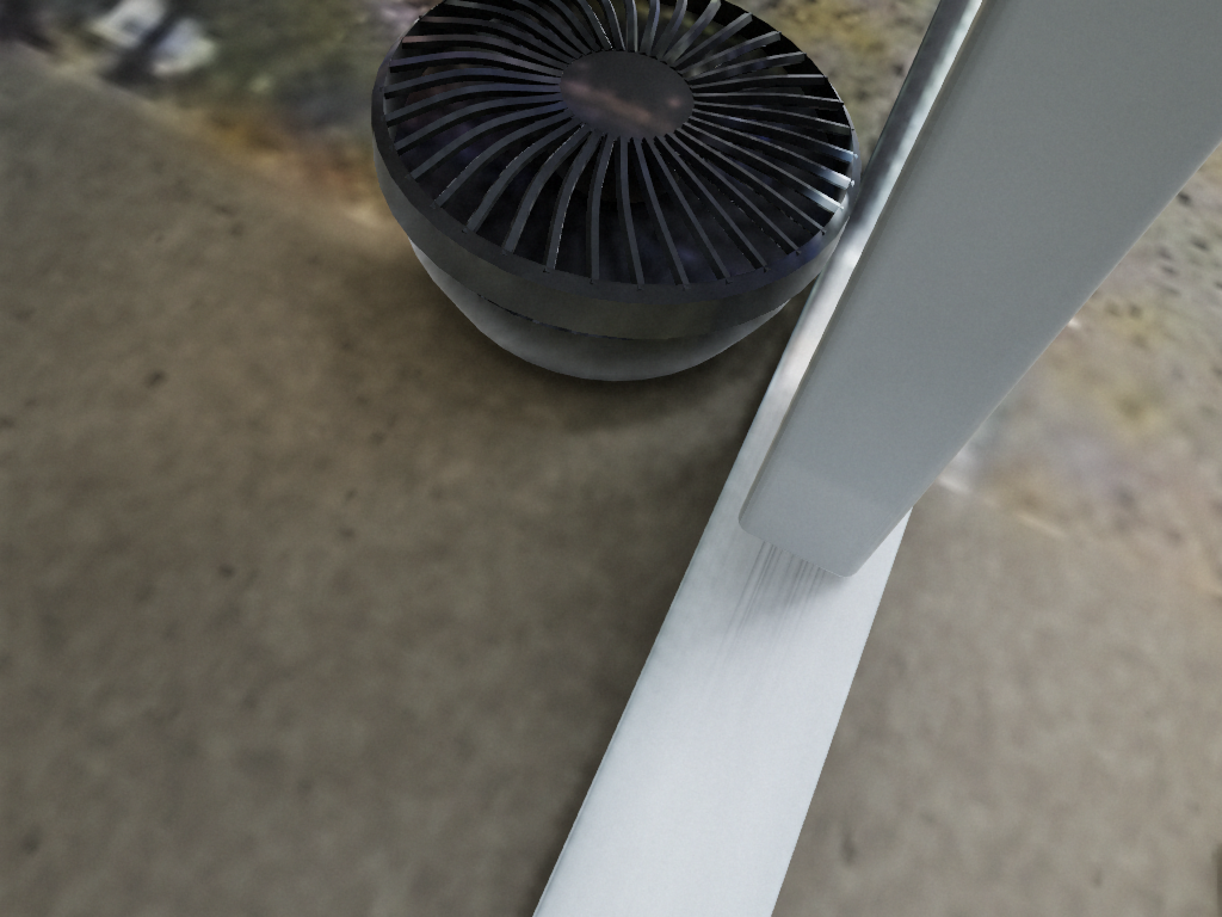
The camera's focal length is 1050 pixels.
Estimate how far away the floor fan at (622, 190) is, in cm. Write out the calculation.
Actual size ≈ 19.6 cm
Edge pixels: (381, 190), (858, 190)
Size in the image = 858 − 381 = 477 px
Depth = focal length × actual size ÷ size in the image = 1050 × 19.6 ÷ 477 = 43.1 cm
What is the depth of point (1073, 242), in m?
0.22
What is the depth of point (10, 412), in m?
0.44
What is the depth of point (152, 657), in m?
0.40
